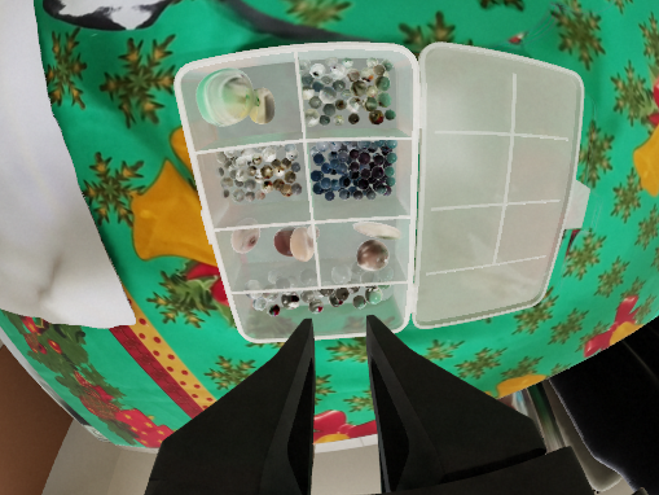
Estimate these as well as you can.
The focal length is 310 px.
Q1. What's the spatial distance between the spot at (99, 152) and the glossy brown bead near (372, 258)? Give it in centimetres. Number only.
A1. 15.4

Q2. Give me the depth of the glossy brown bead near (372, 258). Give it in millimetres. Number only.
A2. 149

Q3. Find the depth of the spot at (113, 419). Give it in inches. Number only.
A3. 10.5

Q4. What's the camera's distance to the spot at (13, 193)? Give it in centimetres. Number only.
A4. 12.8

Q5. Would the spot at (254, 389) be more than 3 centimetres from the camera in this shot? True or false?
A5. True

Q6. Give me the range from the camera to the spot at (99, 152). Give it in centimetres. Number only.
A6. 12.9

